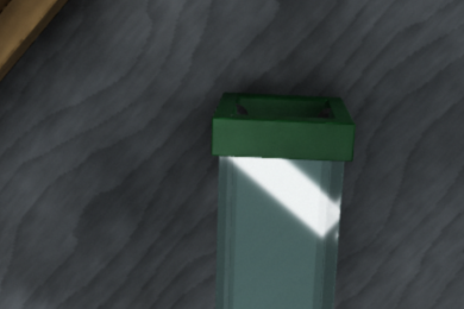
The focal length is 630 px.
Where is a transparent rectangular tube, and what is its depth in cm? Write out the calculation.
Pixel: (307, 139)
Edges: (217, 200), (341, 200)
Apparent span = 341 - 217 = 124 px
True span ≈ 2.1 cm
Distance from the camera = focal length * true span / apparent span = 630 * 2.1 / 124 = 10.7 cm
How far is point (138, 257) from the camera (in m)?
0.132
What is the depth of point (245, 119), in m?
0.101
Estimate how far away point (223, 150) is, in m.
0.103
